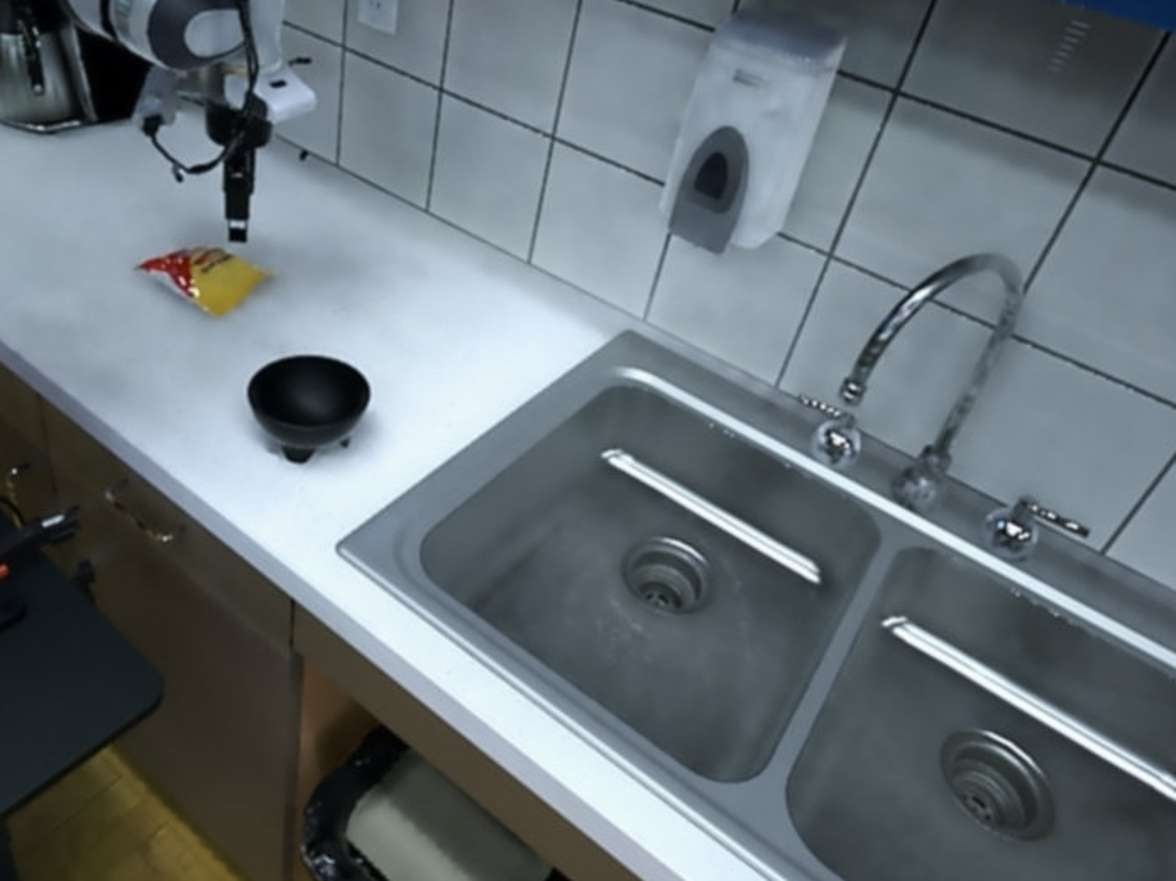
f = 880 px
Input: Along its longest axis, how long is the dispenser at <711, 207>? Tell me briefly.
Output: Along its longest axis, the dispenser at <711, 207> measures 5.5 inches.
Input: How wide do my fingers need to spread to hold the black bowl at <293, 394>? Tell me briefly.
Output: Edge to edge, the black bowl at <293, 394> spans 4.7 inches.
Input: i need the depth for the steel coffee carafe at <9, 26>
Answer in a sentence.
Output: The steel coffee carafe at <9, 26> sits 52.1 inches from the camera.
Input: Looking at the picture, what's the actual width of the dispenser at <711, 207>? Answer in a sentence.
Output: To fit around the dispenser at <711, 207>, the fingers should spread 2.9 inches.
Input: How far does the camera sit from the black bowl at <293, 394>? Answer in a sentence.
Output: The distance from the camera to the black bowl at <293, 394> is 37.1 inches.
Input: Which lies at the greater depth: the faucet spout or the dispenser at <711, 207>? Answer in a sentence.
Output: Of the faucet spout and the dispenser at <711, 207>, the more remote from the camera is the dispenser.
